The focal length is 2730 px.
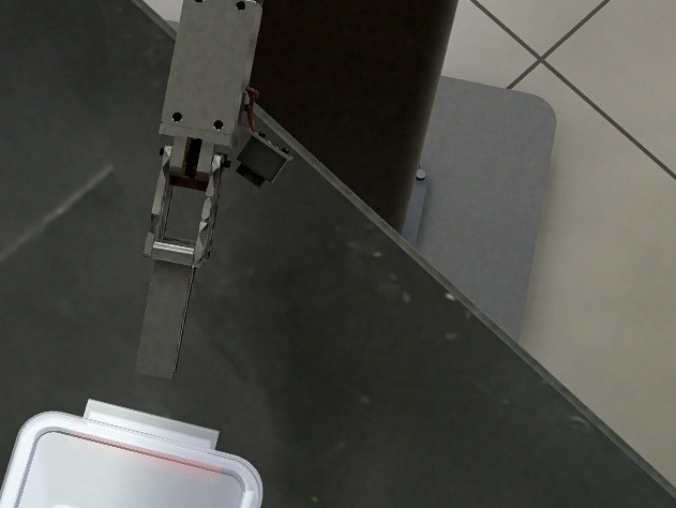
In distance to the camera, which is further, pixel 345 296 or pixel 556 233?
pixel 556 233

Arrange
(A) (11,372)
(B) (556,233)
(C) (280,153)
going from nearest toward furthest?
(C) (280,153) < (A) (11,372) < (B) (556,233)

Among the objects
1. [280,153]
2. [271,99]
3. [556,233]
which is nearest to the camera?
[280,153]

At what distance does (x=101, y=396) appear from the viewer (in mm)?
1665

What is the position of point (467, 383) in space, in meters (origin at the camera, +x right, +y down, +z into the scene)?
(0.080, 0.080, 1.689)

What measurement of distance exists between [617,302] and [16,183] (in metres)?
1.03

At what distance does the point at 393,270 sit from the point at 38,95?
25.6 centimetres

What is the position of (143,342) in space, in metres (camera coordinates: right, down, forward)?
(-0.108, 0.049, 1.513)

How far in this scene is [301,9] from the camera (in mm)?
2050

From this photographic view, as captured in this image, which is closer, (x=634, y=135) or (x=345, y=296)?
(x=345, y=296)

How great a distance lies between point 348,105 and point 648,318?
1.885ft

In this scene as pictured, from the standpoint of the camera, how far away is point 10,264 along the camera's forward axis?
1.70 metres

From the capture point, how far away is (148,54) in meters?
1.77

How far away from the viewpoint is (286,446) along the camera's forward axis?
5.448ft

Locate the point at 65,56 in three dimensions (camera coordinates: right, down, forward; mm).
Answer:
(-176, -128, 1764)

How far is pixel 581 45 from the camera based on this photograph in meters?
2.75

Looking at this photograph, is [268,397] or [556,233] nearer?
[268,397]

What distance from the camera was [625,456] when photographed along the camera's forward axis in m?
1.68

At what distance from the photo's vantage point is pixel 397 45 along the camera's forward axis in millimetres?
2072

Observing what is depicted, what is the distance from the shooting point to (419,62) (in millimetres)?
2089

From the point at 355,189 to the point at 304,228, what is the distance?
22.41 inches

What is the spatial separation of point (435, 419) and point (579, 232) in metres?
1.01

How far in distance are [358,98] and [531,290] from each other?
532 millimetres
